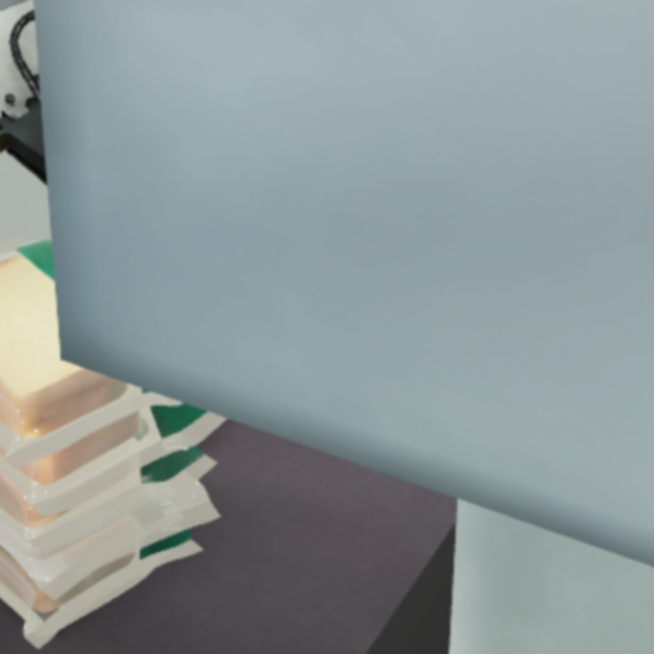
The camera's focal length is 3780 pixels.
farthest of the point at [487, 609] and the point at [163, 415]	the point at [163, 415]
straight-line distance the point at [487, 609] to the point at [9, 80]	0.46 meters
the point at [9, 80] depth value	1.89 meters
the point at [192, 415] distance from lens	1.91 meters
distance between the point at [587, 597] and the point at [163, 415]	0.41 meters
